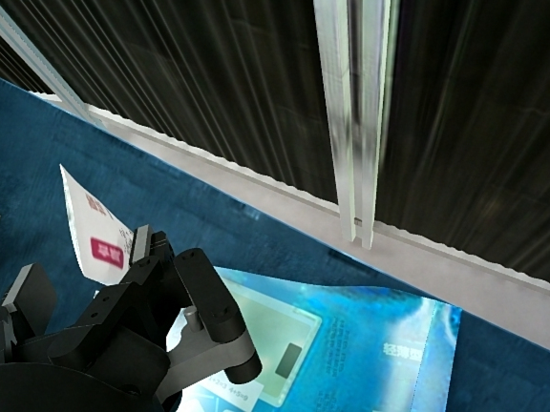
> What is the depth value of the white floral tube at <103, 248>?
The white floral tube at <103, 248> lies at roughly 0.295 metres from the camera.
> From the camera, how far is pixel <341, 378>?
The camera sees pixel <341, 378> at a depth of 0.412 metres.
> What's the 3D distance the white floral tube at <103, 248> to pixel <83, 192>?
The real-world distance between the white floral tube at <103, 248> and pixel <83, 192> is approximately 0.028 metres.
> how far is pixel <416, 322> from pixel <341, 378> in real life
The vector from pixel <341, 378> to pixel <416, 322> has a length of 0.059 metres.
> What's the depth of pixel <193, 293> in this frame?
Along the camera's viewing axis, pixel <193, 293> is 0.216 metres out.
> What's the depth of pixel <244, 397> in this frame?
In camera coordinates, pixel <244, 397> has a depth of 0.414 metres.
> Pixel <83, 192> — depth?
In this image, the depth of pixel <83, 192> is roughly 0.298 metres.
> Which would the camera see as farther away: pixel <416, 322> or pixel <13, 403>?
Of pixel <416, 322> and pixel <13, 403>, the one farther from the camera is pixel <416, 322>.
